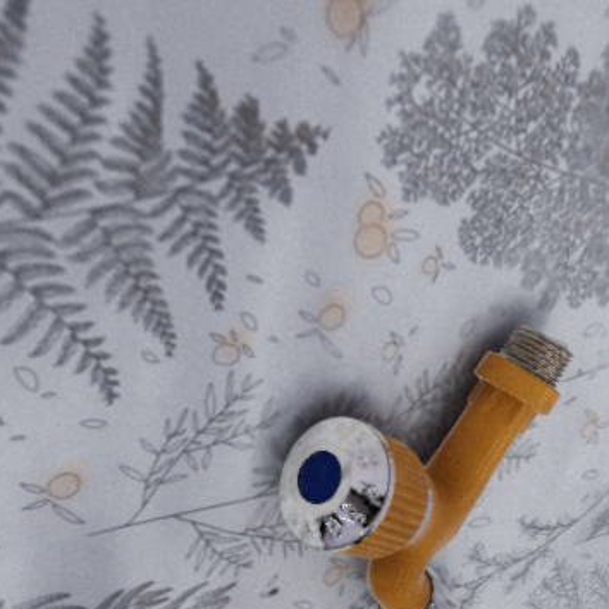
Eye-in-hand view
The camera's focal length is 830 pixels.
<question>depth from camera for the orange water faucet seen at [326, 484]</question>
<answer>About 22.7 cm from the camera.</answer>
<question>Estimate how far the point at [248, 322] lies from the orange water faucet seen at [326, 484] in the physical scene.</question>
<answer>About 5.0 cm, straight-line.</answer>
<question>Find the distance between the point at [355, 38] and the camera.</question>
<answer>Close to 21.7 cm.</answer>
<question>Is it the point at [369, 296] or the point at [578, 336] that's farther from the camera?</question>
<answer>The point at [578, 336], by depth.</answer>
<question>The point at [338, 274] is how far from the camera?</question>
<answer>The camera is 23.9 cm from the point at [338, 274].</answer>
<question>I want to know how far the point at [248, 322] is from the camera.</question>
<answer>Estimated at 22.9 cm.</answer>
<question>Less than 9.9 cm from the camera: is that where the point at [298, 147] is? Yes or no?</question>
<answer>no</answer>
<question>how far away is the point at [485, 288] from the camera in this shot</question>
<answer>Around 27.0 cm.</answer>
